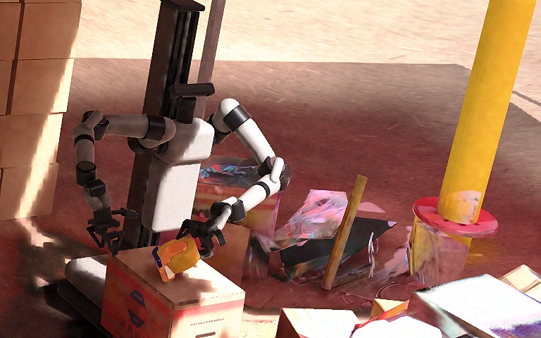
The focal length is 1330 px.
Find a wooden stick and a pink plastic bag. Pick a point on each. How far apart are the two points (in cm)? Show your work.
Wooden stick: at (355, 198), depth ≈ 544.9 cm
Pink plastic bag: at (303, 226), depth ≈ 545.1 cm
Gap in the image plane ≈ 24.0 cm
Depth gap = 545.1 − 544.9 = 0.2 cm
Distance = √(gap in the image plane² + depth gap²) = √(24.0² + 0.2²) = 24.0 cm
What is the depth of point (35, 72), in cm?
540.6
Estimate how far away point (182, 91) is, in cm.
456.4
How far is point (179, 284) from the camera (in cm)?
425.8
